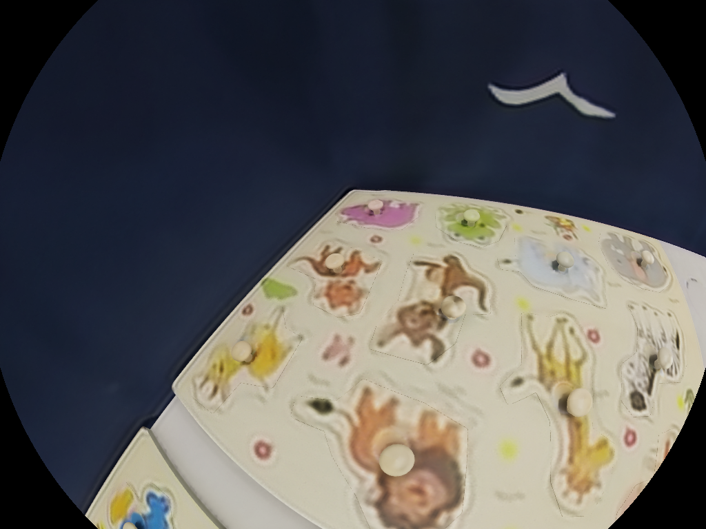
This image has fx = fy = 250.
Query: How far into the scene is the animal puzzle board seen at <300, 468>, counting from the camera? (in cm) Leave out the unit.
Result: 7.4
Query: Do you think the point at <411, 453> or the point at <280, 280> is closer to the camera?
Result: point at <411, 453>
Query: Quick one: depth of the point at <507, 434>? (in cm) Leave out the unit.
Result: 6.6
